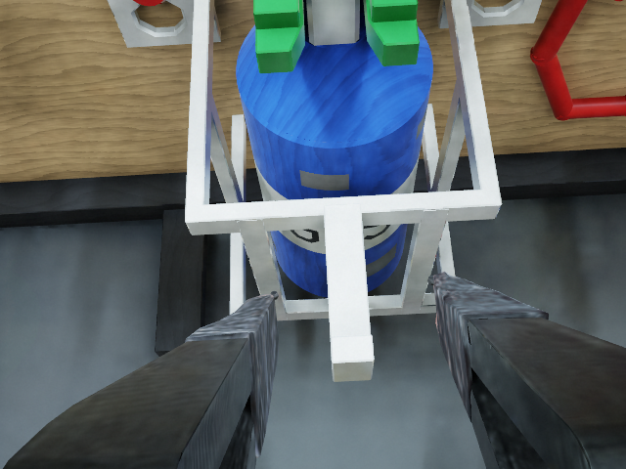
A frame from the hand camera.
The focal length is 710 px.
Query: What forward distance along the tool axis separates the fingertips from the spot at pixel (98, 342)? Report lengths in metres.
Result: ~0.078 m
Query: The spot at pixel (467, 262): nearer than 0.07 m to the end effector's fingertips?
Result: No
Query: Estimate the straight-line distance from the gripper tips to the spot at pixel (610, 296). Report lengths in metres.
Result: ~0.147 m
